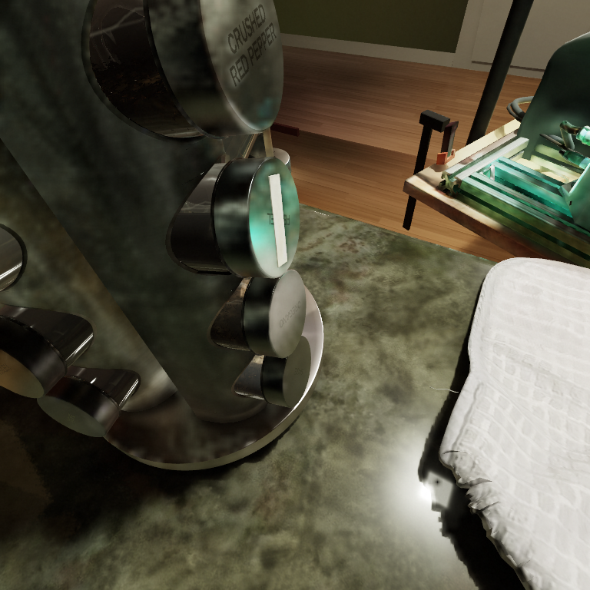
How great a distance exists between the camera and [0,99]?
90 millimetres

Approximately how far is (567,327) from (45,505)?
41.7cm

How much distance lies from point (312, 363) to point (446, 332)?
0.419 feet

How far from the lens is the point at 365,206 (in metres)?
1.922

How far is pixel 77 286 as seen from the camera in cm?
17.1

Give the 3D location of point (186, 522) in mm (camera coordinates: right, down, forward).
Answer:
(-70, 146, 234)

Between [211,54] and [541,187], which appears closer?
[211,54]

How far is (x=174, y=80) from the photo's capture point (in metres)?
0.084

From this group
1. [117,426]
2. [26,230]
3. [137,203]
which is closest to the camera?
[137,203]

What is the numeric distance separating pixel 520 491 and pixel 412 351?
12.4 centimetres

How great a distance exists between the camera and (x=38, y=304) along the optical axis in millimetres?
166

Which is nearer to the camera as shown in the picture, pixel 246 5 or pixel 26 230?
pixel 246 5

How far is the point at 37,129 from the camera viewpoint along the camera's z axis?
95mm

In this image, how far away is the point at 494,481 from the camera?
0.201 metres

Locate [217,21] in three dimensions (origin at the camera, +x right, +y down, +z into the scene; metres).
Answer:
(-0.017, -0.060, 0.080)

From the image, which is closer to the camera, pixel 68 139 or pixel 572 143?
pixel 68 139

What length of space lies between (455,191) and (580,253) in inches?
8.29

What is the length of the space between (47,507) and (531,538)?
0.963 feet

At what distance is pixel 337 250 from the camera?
0.388 m

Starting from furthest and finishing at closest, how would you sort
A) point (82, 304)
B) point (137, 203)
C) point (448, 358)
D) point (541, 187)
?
point (541, 187), point (448, 358), point (82, 304), point (137, 203)

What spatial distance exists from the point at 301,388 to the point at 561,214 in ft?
1.761

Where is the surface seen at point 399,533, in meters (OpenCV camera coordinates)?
(0.064, 0.147, 0.224)

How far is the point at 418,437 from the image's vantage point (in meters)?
0.260
